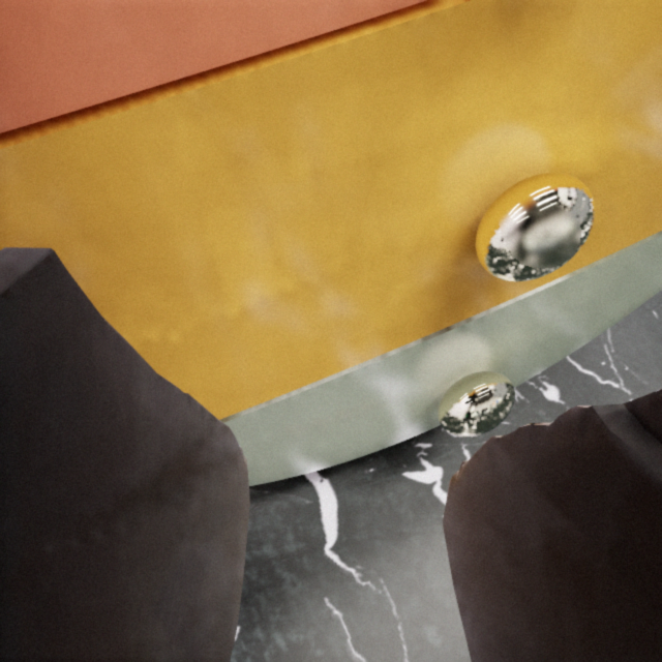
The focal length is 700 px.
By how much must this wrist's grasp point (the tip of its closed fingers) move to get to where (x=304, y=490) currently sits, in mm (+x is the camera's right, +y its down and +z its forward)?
(-12, 40, 147)

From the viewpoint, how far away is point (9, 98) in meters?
0.078

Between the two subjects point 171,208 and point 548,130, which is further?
point 548,130

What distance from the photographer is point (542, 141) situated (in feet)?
0.398

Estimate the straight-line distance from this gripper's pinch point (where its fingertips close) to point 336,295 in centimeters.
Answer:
4.3

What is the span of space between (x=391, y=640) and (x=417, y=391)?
0.277ft

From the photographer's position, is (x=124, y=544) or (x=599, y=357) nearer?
(x=124, y=544)

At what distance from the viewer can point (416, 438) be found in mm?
251

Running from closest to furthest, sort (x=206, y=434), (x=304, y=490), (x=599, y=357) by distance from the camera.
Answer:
1. (x=206, y=434)
2. (x=304, y=490)
3. (x=599, y=357)

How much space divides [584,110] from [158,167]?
2.90 inches

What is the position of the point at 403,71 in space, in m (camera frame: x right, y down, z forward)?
(0.010, -0.036, 0.096)

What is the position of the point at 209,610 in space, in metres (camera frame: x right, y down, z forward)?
(-0.012, 0.028, 0.071)

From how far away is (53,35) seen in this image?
74mm

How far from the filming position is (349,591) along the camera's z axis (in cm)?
22.5

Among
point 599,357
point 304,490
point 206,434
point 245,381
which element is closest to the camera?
point 206,434

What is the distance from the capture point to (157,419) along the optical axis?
0.161ft

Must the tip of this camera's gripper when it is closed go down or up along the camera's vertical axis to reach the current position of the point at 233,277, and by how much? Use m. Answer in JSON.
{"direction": "up", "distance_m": 0.024}

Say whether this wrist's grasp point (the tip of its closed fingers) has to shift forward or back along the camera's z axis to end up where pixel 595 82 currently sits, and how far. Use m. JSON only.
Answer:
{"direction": "forward", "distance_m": 0.019}

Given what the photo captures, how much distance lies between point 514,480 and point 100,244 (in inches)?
2.55

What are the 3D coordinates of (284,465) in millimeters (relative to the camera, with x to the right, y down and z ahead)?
(-13, 38, 195)

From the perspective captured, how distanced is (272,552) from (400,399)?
8.0 centimetres

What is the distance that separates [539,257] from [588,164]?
2.5 cm

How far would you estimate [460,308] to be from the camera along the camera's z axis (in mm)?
159

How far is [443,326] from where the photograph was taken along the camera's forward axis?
0.535ft

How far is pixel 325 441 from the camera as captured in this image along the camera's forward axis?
7.52 inches

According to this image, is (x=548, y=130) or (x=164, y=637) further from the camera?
(x=548, y=130)

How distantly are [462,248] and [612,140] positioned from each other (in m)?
0.034
